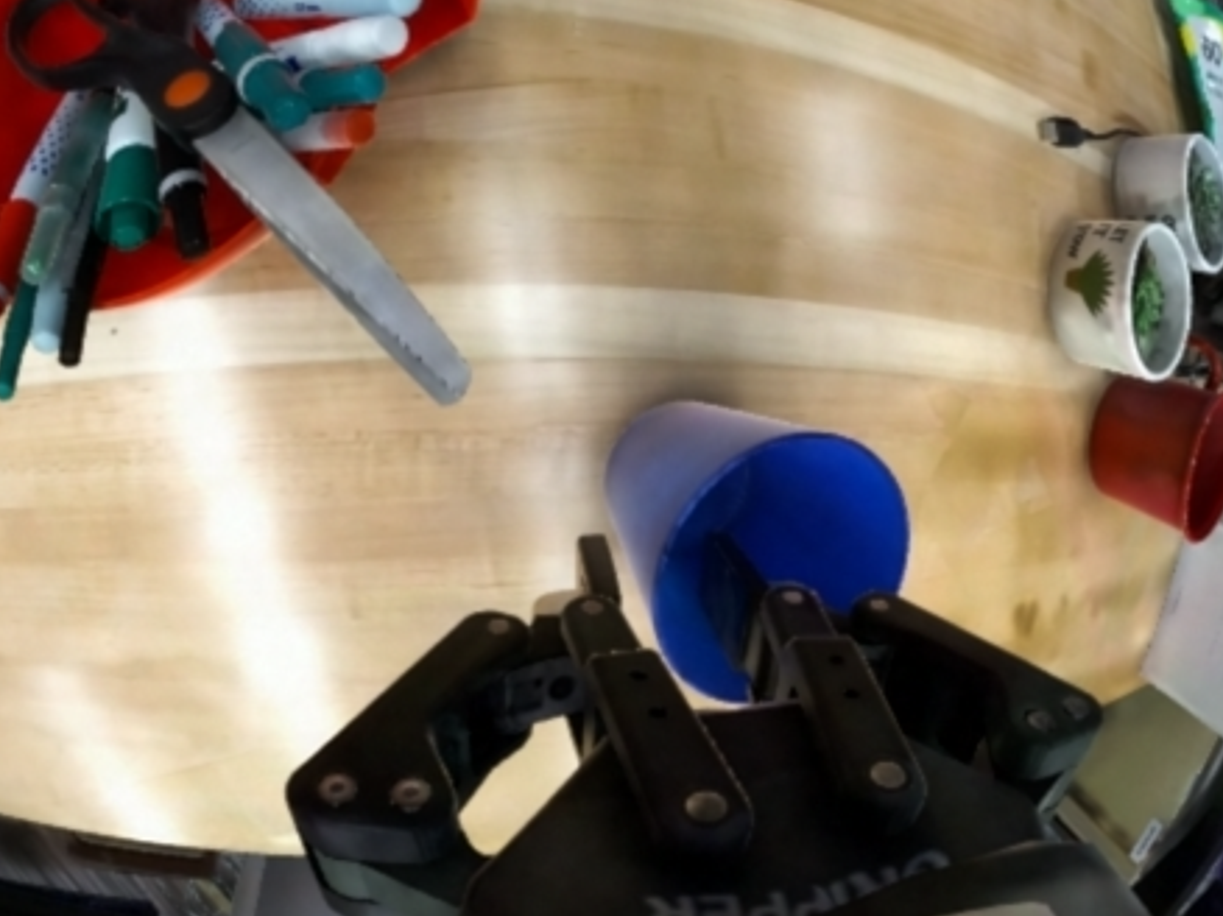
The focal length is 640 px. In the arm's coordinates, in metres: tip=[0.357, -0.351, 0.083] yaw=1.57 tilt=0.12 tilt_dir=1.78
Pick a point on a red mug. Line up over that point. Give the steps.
Red mug: pixel (1182, 464)
Going straight down, the gripper lands at: (642, 551)
Error right in the picture ≈ 0.306 m
Error up in the picture ≈ 0.014 m
Picture right, in the arm's axes = (cos(yaw), sin(yaw)) = (cos(1.57), sin(1.57)) = (0.001, 1.000)
Picture up, in the arm's axes = (-sin(yaw), cos(yaw)) = (-1.000, 0.001)
Move = error right × picture right + error up × picture up = 0.306 × (0.001, 1.000) + 0.014 × (-1.000, 0.001) = (-0.014, 0.306) m
New position = tip + move = (0.357, -0.351) + (-0.014, 0.306) = (0.343, -0.045) m
Length of the move = √((-0.014)² + 0.306²) = 0.306 m
Already lined up (within 0.02 m)? 0.306 ≥ 0.02, so no
